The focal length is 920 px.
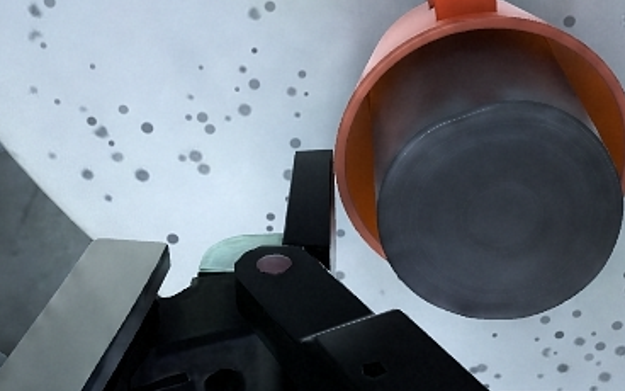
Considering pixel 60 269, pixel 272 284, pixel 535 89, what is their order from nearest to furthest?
pixel 272 284, pixel 535 89, pixel 60 269

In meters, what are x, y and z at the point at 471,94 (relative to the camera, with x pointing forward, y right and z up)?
(0.153, 0.027, 0.017)

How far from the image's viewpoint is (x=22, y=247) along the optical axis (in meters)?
0.900

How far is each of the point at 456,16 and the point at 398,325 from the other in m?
0.086

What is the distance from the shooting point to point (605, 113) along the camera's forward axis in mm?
181

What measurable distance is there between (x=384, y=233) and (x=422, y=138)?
0.062 ft

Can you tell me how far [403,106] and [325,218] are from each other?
0.038 m

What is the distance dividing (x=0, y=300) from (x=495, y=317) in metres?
0.842

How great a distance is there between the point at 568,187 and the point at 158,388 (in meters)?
0.077

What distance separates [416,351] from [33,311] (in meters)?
0.896

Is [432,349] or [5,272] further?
[5,272]

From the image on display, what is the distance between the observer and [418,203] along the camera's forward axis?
156 millimetres

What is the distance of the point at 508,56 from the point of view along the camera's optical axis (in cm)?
16.6

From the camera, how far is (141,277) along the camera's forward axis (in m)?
0.109

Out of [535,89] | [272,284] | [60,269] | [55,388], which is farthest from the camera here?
[60,269]

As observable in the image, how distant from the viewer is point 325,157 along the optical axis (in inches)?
6.08

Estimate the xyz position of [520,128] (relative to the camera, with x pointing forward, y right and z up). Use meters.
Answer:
(0.149, 0.034, 0.011)

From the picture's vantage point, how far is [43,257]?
905mm

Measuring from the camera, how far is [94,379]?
94 millimetres

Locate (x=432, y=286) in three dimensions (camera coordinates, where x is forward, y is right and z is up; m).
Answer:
(0.164, 0.021, -0.016)

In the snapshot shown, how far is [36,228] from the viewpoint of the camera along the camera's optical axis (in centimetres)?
89.0
